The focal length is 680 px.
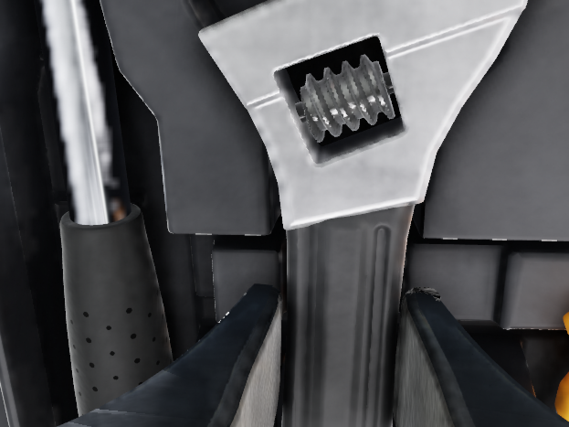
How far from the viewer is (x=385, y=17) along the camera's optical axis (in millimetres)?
94

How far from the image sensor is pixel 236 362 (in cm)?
8.9

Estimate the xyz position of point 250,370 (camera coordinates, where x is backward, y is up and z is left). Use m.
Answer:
(-0.089, -0.021, 0.004)

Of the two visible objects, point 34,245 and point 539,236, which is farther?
point 34,245

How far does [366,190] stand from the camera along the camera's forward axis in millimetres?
104

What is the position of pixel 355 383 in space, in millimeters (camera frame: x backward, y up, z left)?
(-116, -29, -12)

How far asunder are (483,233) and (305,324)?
3.4cm

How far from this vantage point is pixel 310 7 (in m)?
0.095

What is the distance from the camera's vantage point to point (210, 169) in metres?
0.115

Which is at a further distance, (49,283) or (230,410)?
(49,283)

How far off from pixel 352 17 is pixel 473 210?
0.129 ft

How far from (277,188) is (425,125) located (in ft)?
0.110

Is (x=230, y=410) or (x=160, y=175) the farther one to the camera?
(x=160, y=175)

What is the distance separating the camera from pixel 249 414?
0.289 feet

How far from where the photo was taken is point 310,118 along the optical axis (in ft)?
0.335

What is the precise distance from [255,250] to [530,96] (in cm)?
5.5

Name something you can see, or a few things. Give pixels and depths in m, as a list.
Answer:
- adjustable wrench [339, 341]: 0.113 m

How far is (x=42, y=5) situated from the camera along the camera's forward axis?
0.113 m
